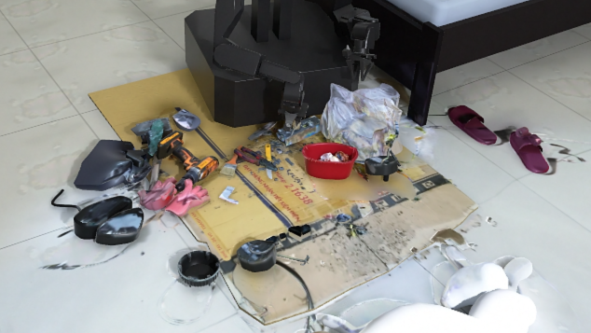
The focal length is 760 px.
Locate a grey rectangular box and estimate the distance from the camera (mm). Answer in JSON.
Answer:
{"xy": [308, 131], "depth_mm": 2957}

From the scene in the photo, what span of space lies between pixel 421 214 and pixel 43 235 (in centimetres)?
127.2

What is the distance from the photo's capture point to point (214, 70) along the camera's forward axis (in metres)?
2.88

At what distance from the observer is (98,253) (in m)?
2.43

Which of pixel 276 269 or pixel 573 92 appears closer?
pixel 276 269

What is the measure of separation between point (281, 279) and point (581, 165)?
1.31 m

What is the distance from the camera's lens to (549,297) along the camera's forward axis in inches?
94.06

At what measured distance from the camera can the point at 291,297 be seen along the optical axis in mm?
2316

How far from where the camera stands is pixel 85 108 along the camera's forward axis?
3062 millimetres

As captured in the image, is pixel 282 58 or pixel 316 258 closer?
pixel 316 258

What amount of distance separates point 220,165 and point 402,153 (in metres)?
0.70

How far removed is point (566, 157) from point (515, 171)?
0.25 meters

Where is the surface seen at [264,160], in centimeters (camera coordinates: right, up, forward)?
(-11.5, 2.1, 281.0)

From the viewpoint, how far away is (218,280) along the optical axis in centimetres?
236.7

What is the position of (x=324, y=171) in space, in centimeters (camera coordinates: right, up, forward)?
(10.5, -1.7, 274.6)

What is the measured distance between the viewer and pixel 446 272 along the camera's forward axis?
2.44 m

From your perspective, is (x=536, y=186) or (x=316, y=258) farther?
(x=536, y=186)

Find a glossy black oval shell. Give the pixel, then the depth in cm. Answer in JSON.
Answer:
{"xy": [133, 219], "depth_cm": 248.4}

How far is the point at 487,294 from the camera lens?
2194mm
